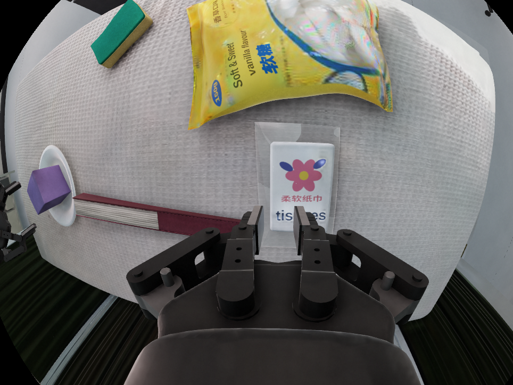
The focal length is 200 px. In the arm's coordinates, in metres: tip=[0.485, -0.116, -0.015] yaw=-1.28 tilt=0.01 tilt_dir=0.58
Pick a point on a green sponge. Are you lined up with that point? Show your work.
Green sponge: pixel (121, 37)
Spot straight below the gripper: (279, 193)
Gap right in the picture ≈ -0.215 m
Gap up in the picture ≈ 0.226 m
Picture right, in the arm's axes = (cos(yaw), sin(yaw)) = (cos(-1.28), sin(-1.28)) = (0.287, -0.958)
Picture up, in the arm's axes = (-sin(yaw), cos(yaw)) = (0.958, 0.287)
Move = gap right × picture right + gap up × picture up = -0.215 × (0.287, -0.958) + 0.226 × (0.958, 0.287) = (0.155, 0.271) m
New position = tip + move = (0.485, -0.116) + (0.155, 0.271) = (0.640, 0.155) m
Distance to move = √(0.155² + 0.271²) = 0.312 m
Lined up (within 0.02 m)? 0.312 ≥ 0.02, so no
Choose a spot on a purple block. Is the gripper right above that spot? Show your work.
Purple block: pixel (51, 183)
Spot straight below the gripper: (279, 193)
Gap right in the picture ≈ -0.416 m
Gap up in the picture ≈ 0.026 m
Picture right, in the arm's axes = (cos(yaw), sin(yaw)) = (cos(-1.28), sin(-1.28)) = (0.287, -0.958)
Picture up, in the arm's axes = (-sin(yaw), cos(yaw)) = (0.958, 0.287)
Move = gap right × picture right + gap up × picture up = -0.416 × (0.287, -0.958) + 0.026 × (0.958, 0.287) = (-0.094, 0.406) m
New position = tip + move = (0.485, -0.116) + (-0.094, 0.406) = (0.391, 0.290) m
Distance to move = √((-0.094)² + 0.406²) = 0.417 m
Lined up (within 0.02 m)? 0.417 ≥ 0.02, so no
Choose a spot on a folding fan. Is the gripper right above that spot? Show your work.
Folding fan: pixel (97, 205)
Spot straight below the gripper: (279, 193)
Gap right in the picture ≈ -0.288 m
Gap up in the picture ≈ -0.020 m
Picture right, in the arm's axes = (cos(yaw), sin(yaw)) = (cos(-1.28), sin(-1.28)) = (0.287, -0.958)
Picture up, in the arm's axes = (-sin(yaw), cos(yaw)) = (0.958, 0.287)
Move = gap right × picture right + gap up × picture up = -0.288 × (0.287, -0.958) + (-0.020) × (0.958, 0.287) = (-0.102, 0.270) m
New position = tip + move = (0.485, -0.116) + (-0.102, 0.270) = (0.383, 0.154) m
Distance to move = √((-0.102)² + 0.270²) = 0.289 m
Lined up (within 0.02 m)? 0.289 ≥ 0.02, so no
